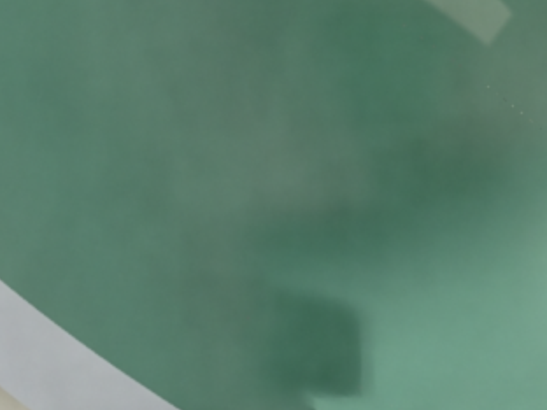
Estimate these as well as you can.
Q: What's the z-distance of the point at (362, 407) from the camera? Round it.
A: 10 centimeters
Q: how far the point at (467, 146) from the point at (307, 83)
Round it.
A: 3 centimeters
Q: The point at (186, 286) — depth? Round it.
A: 10 centimeters
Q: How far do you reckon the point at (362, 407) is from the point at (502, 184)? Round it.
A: 5 centimeters
